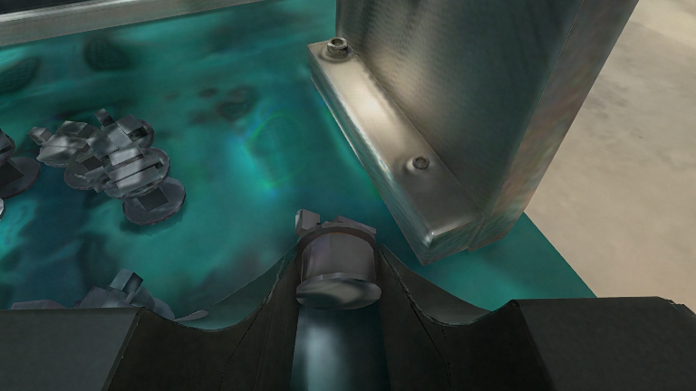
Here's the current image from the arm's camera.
Work out how far the metallic spool at <341, 286> is from the camera's viewpoint. Give it in centimeters. No need to be exact. Leave out the unit. 12
whether point <473, 317> is farther from the viewer than the empty bobbin at <140, 194> no
Which one's nearer, point <377, 284> or point <410, 345>? point <410, 345>
From point <115, 152>, how far is the metallic spool at <341, 286>, in centimeters? No need to be exact. Leave out the unit. 12
Please report the distance between the lens and point <298, 288>. Give it in centimeters. No need to be exact. Leave out the unit. 13
Checking: how far is point <251, 306> from my camera right now, in centimeters? No need to be exact. Leave out the unit. 8
What's the distance from my viewpoint to point <115, 152>, in centimeters? No need to be exact. Leave out the unit. 16
